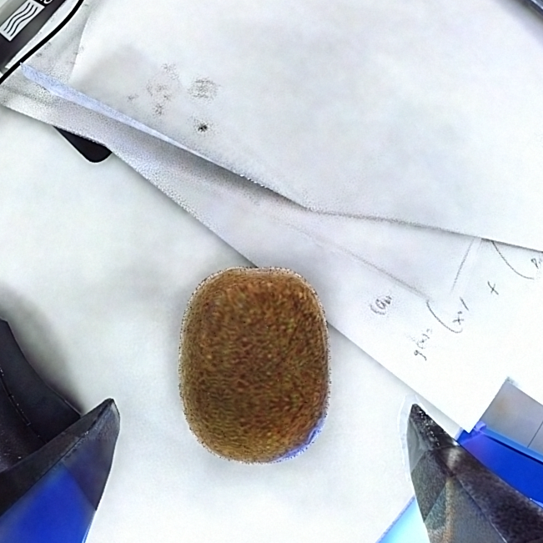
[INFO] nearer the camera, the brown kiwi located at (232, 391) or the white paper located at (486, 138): The brown kiwi
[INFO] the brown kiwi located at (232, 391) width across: 5 centimeters
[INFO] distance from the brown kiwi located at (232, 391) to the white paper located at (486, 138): 17 centimeters
